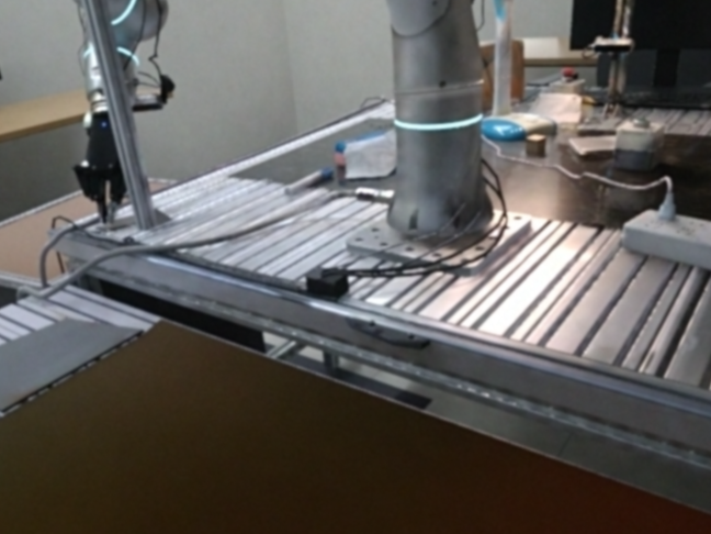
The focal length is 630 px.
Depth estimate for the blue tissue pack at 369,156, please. 4.4 ft.
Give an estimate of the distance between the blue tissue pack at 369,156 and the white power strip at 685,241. 2.2 ft.
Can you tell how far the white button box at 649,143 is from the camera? 3.9 ft.
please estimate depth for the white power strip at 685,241 2.8 ft.
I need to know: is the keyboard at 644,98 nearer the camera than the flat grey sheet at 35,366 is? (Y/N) N.
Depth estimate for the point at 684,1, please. 5.8 ft.
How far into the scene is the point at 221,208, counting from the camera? 4.0 ft.
